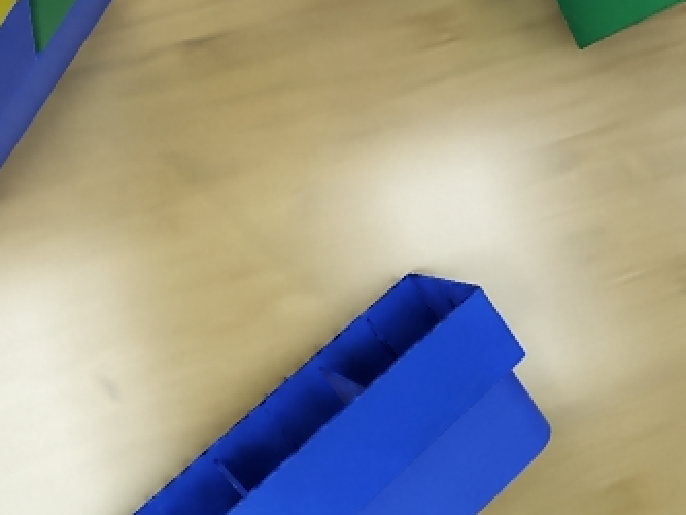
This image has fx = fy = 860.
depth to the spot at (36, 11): 5 in
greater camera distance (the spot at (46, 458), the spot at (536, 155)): the spot at (536, 155)
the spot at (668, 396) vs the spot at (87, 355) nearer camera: the spot at (87, 355)
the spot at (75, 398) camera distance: 7 in
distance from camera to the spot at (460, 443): 7 in
